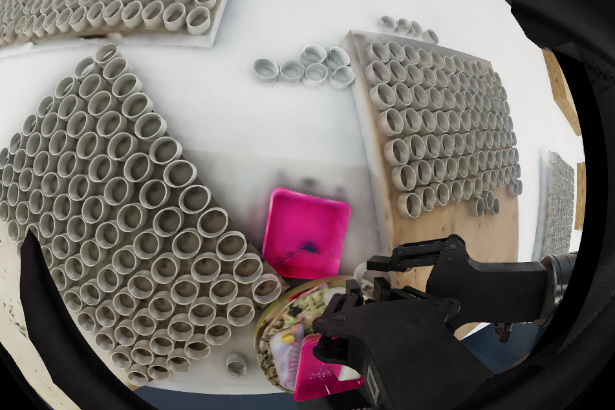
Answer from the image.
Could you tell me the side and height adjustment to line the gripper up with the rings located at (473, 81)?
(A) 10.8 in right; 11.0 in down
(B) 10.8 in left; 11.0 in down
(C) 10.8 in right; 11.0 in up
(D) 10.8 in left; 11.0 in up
C
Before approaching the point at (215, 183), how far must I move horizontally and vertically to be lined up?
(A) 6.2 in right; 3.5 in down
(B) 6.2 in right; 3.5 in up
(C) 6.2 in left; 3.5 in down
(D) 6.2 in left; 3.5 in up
D
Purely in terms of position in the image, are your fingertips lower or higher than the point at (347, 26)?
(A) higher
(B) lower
B
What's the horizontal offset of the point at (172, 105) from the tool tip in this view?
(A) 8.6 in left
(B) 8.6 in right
A
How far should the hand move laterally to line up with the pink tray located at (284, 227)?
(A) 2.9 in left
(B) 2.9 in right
A
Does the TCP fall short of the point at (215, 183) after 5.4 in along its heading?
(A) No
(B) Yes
A
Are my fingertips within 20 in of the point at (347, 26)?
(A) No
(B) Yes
B
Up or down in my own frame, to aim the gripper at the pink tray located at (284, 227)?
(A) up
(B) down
A
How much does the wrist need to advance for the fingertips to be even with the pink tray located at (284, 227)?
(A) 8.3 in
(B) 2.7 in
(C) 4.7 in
C
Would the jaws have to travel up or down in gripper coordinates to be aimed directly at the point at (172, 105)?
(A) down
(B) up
B
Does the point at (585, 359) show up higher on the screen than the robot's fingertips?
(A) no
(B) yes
A
